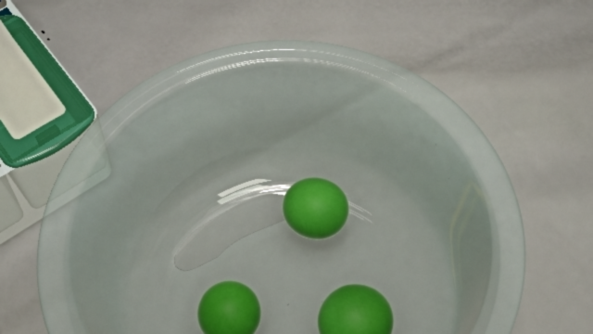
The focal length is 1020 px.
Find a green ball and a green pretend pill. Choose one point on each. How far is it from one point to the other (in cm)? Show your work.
Green ball: pixel (327, 209), depth ~ 25.1 cm
Green pretend pill: pixel (231, 316), depth ~ 23.8 cm
Offset in the image plane ~ 3.4 cm
Depth offset = 25.1 - 23.8 = 1.3 cm
Total distance = sqrt(offset in the image plane**2 + depth offset**2) = sqrt(3.4**2 + 1.3**2) = 3.6 cm
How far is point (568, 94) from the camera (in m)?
0.29
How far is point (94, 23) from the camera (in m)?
0.31
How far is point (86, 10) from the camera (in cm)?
31.0
